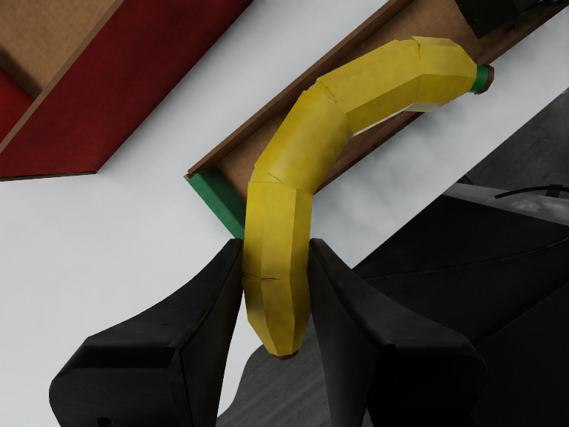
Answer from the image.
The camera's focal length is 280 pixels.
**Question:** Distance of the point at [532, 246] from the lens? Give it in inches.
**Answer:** It's about 14.0 inches away.

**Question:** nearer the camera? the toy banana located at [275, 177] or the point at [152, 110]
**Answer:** Going with the toy banana located at [275, 177].

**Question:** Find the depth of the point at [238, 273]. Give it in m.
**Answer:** Looks like 0.104 meters.

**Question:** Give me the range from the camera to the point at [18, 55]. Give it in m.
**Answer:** Somewhere near 0.185 meters.

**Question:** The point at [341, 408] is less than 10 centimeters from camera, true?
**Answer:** Yep.

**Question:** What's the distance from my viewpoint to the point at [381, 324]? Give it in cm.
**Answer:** Around 5.8 centimeters.

